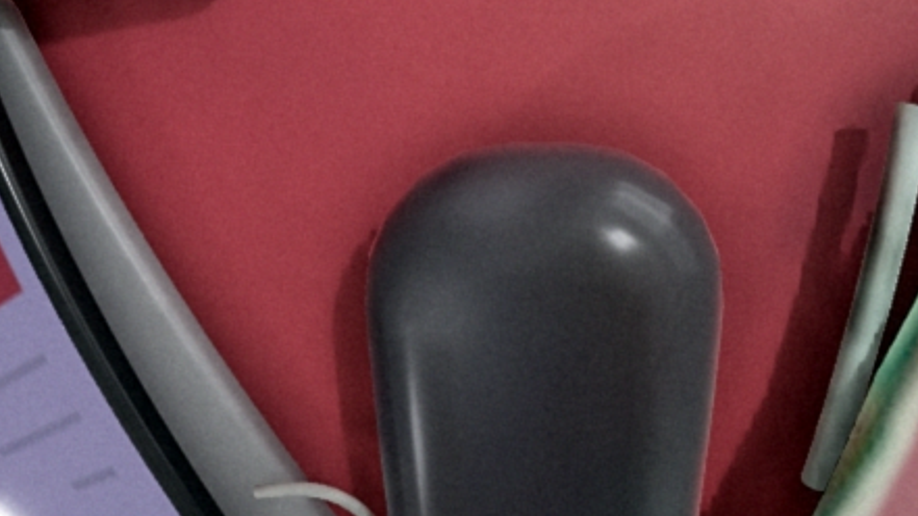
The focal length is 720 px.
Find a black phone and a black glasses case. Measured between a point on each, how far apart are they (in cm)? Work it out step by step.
Black phone: pixel (23, 379), depth ≈ 10.8 cm
Black glasses case: pixel (515, 417), depth ≈ 9.2 cm
Gap across the image ≈ 8.9 cm
Depth gap = 10.8 - 9.2 = 1.6 cm
Total distance = √(gap across the image² + depth gap²) = √(8.9² + 1.6²) = 9.0 cm
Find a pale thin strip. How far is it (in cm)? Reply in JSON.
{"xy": [904, 190], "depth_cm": 9.7}
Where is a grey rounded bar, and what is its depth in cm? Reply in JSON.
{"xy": [155, 319], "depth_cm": 11.3}
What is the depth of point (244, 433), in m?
0.122
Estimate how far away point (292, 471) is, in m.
0.128
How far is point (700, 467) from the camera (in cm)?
10.2
